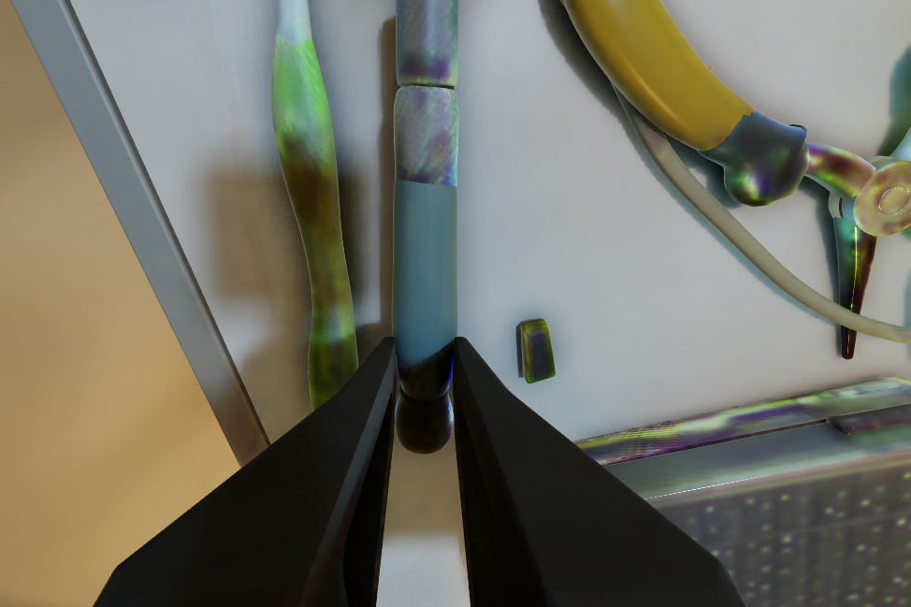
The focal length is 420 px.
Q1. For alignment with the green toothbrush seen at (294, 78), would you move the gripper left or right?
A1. Hmm, left.

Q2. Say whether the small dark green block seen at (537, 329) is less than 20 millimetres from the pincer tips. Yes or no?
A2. No

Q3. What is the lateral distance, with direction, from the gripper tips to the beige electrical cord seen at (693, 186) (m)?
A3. About 0.075 metres to the right, I think.

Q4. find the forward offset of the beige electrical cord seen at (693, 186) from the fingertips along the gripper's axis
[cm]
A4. 2.2 centimetres or so.

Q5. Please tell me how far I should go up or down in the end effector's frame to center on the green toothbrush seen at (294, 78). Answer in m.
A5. The gripper should go 0.069 metres up.

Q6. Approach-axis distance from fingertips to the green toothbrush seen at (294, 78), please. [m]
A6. Around 0.019 metres to go.

